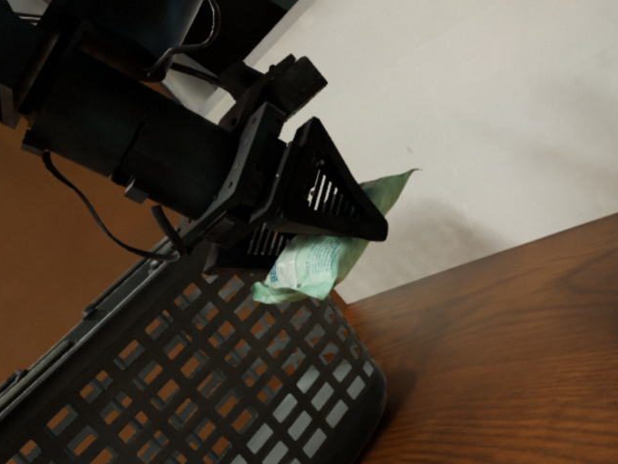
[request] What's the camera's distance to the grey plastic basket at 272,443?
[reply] 0.669 meters
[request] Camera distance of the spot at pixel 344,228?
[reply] 0.427 meters
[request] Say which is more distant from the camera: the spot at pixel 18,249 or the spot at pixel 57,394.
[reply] the spot at pixel 18,249
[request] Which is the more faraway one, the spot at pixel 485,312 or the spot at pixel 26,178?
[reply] the spot at pixel 26,178
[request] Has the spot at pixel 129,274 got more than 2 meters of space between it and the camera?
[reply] nope
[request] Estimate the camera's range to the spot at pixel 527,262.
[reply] 0.822 meters
